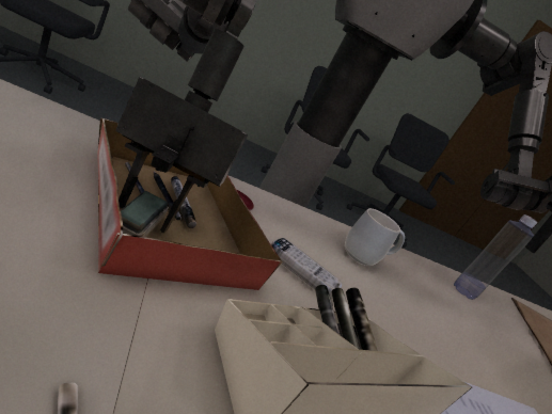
**How far is the white mug seen at 373,244 from where the picture was taken?**
The white mug seen at 373,244 is at a depth of 85.3 cm.

**Give me the direct distance from the clear water bottle seen at 510,243 to the dark marker seen at 326,304.**
From the clear water bottle seen at 510,243 to the dark marker seen at 326,304 it is 64.7 cm.

**Seen from the camera, which is farther off, the clear water bottle seen at 510,243 or the dark marker seen at 326,304?**
Comparing the dark marker seen at 326,304 and the clear water bottle seen at 510,243, the more distant object is the clear water bottle.

**i need the depth for the cream open box seen at 313,395**
The distance from the camera to the cream open box seen at 313,395 is 33.7 cm.

**Compute the depth of the mottled marker seen at 368,344 in camera coordinates.**
The depth of the mottled marker seen at 368,344 is 52.8 cm.

**What is the depth value of the spot at 489,49?**
The spot at 489,49 is at a depth of 111.2 cm.

**How distant is the mottled marker seen at 368,344 from the cream open box seen at 313,395?**
Measured in 3D, the distance from the cream open box seen at 313,395 to the mottled marker seen at 368,344 is 21.2 cm.

**Farther one, the spot at 390,51 or the spot at 101,132?**
As for the spot at 390,51 and the spot at 101,132, the farther away is the spot at 390,51.

